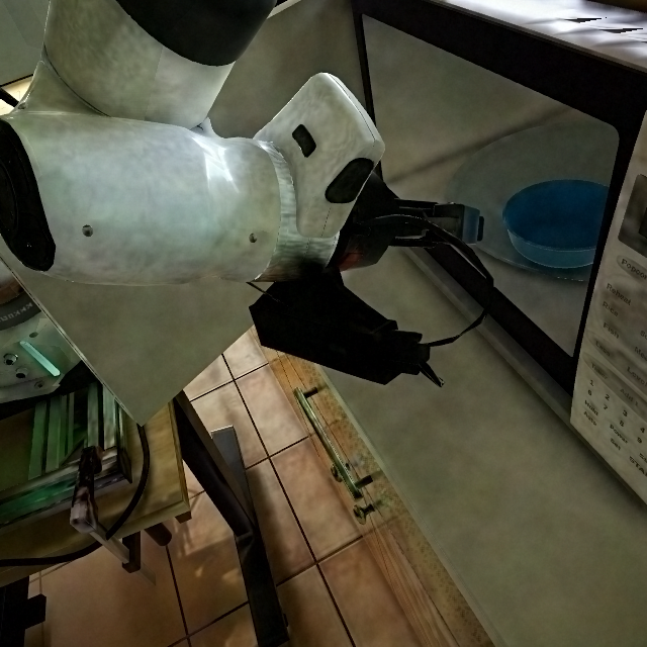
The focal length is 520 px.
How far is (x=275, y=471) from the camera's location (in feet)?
5.121

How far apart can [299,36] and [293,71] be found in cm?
3.1

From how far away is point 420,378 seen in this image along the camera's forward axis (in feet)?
1.774

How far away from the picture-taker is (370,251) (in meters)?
0.364

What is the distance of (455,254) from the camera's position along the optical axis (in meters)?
0.570

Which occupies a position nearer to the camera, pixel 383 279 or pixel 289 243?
pixel 289 243

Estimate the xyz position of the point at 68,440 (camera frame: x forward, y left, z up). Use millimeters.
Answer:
(756, 370, -169)

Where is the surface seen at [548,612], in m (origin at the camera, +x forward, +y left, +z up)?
(0.375, -0.162, -0.207)

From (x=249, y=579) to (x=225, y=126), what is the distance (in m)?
1.099

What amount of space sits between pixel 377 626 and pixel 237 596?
0.365 m

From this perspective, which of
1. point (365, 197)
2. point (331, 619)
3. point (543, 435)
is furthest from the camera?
point (331, 619)

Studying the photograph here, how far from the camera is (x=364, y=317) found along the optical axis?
32.0 cm

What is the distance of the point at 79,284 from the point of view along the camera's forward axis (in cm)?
43.3

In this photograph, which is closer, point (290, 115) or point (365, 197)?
point (290, 115)

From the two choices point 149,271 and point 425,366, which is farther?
point 425,366

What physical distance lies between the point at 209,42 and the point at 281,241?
105mm

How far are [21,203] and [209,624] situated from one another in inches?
52.90

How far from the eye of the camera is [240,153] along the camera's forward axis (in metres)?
0.292

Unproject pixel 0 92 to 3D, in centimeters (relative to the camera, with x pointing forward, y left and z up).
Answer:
(36.1, 22.4, 16.0)

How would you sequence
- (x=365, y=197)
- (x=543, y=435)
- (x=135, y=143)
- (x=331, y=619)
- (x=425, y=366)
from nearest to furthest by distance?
(x=135, y=143) < (x=425, y=366) < (x=365, y=197) < (x=543, y=435) < (x=331, y=619)

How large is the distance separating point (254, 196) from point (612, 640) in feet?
1.235

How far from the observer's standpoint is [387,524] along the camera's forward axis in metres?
0.686

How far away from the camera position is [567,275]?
1.643ft
